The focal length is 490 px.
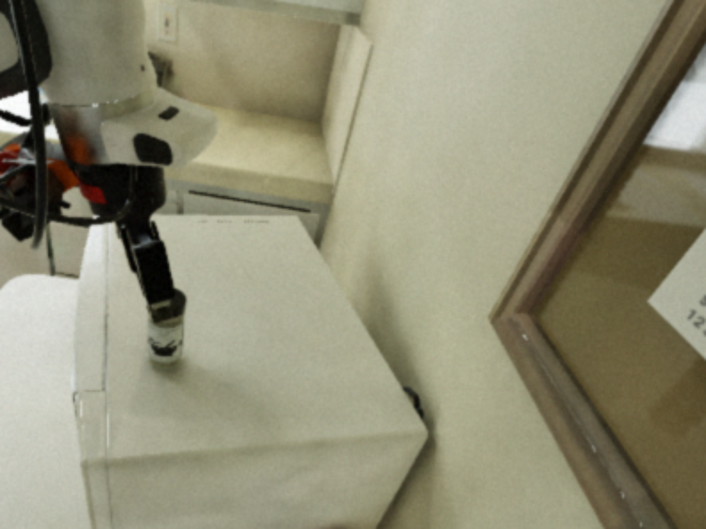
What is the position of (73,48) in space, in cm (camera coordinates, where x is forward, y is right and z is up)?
(31.3, -19.2, 14.5)

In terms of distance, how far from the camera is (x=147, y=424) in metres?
0.465

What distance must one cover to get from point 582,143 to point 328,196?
1.025 metres

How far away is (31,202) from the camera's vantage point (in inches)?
12.21

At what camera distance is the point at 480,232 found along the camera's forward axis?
1.876 ft

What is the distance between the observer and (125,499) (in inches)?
17.70

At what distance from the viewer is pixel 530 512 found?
40.5 cm

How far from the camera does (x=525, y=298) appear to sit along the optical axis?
442 millimetres

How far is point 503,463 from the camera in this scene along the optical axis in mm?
450

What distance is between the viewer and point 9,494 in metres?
0.619

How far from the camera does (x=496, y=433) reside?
469 mm

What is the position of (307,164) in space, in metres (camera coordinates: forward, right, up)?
(1.497, -0.165, 0.283)

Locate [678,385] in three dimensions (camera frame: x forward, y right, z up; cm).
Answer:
(31.1, 16.6, -7.0)

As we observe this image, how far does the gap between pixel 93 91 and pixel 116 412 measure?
1.051 feet
